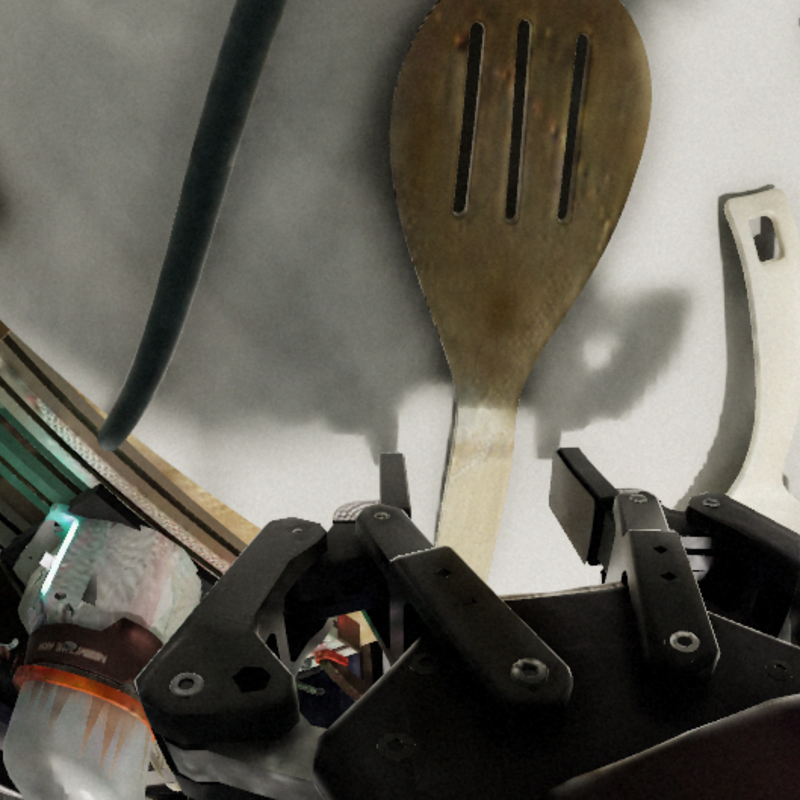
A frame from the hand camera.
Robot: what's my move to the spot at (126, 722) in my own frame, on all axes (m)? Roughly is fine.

0.21 to the left / 0.24 down / 0.07 forward

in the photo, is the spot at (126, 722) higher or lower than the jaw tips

lower

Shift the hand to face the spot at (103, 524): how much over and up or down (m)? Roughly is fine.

0.27 to the left / 0.15 down

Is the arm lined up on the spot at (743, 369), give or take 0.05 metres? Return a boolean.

false

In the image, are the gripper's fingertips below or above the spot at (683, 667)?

above

